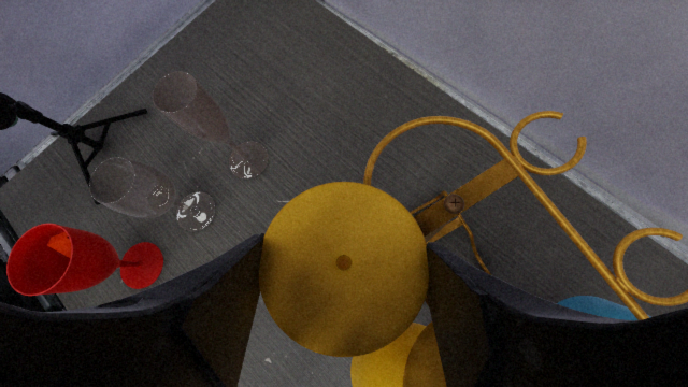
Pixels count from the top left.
The black tripod @ column 72, row 134 and the spot at pixel column 677, row 127 sit about 842 mm from each other.
Comparing how far the spot at pixel column 470, row 361 and the black tripod @ column 72, row 134 are from the camera, the farther is the black tripod @ column 72, row 134.
The segment joining the red wine glass @ column 87, row 263 and the yellow wine glass @ column 330, row 292 has a length of 396 mm.
The 3D distance between the gold wine glass rack @ column 456, row 204 and the clear wine glass @ column 199, row 114 comes to 320 mm.
Looking through the camera, the yellow wine glass @ column 330, row 292 is about 138 mm away.
The estimated depth of the clear wine glass @ column 199, row 114 from the camera is 368 mm.
